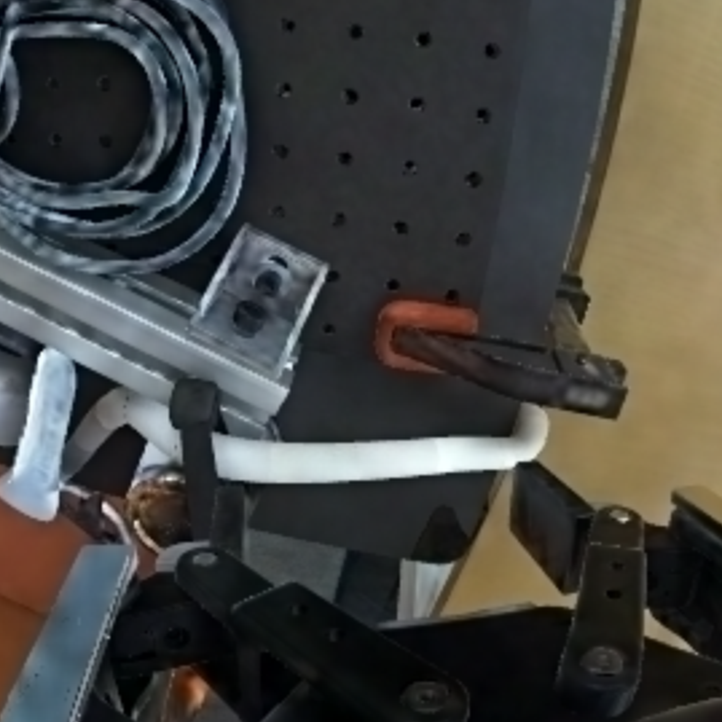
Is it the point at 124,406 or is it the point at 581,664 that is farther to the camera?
the point at 124,406

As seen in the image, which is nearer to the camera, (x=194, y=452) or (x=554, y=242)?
(x=194, y=452)

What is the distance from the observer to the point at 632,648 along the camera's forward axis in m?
0.07

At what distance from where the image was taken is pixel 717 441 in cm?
41.8

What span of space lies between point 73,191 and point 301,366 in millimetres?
134

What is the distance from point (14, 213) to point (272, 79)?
0.393 ft

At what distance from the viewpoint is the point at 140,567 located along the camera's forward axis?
0.99 metres

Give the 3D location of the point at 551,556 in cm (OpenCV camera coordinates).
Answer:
(4.9, 4.8, 14.2)

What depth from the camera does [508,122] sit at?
0.21 meters

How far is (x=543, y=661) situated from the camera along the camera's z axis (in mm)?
83

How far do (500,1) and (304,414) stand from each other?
212 millimetres

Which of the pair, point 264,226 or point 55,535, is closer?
point 264,226

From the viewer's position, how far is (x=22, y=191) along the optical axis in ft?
0.72

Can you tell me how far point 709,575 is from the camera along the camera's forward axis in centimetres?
11.8

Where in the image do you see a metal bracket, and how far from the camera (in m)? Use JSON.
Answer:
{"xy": [259, 283], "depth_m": 0.241}

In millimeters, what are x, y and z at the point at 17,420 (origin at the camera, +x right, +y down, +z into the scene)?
(-170, 29, 266)

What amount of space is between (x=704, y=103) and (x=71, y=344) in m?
0.37

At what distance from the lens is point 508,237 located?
252 mm
